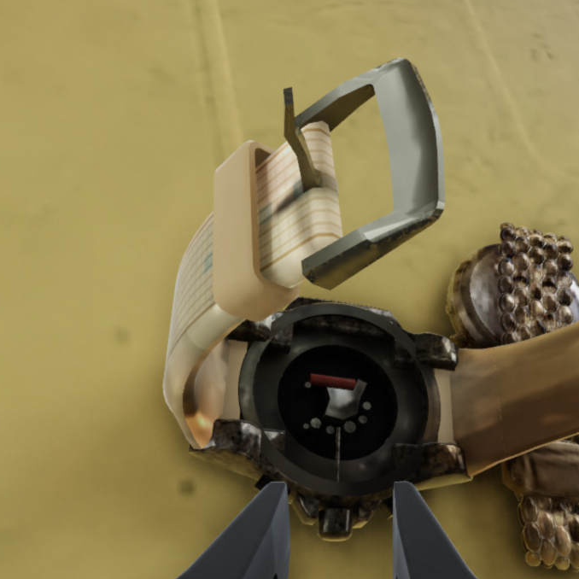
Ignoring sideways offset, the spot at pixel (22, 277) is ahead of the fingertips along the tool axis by 3.9 cm.
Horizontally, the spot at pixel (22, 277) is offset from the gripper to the left.
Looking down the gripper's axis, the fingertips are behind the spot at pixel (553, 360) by 2.5 cm.
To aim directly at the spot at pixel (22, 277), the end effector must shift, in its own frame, up.
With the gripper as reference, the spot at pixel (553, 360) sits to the right.
